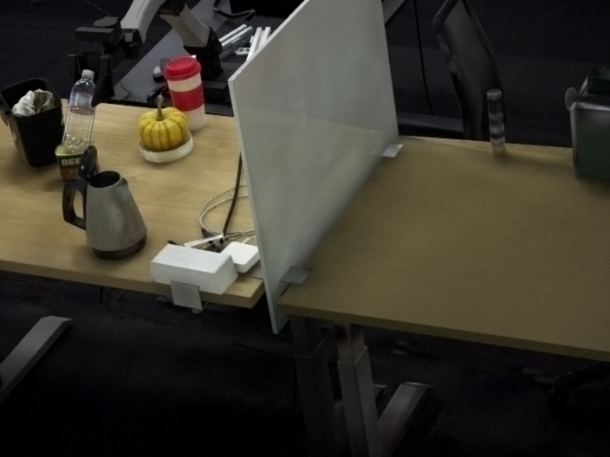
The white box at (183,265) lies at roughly 4.48 meters from the camera.
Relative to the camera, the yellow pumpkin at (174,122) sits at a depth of 4.98 meters.
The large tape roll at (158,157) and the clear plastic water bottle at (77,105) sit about 0.40 meters from each other.
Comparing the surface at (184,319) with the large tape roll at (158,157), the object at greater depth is the surface at (184,319).
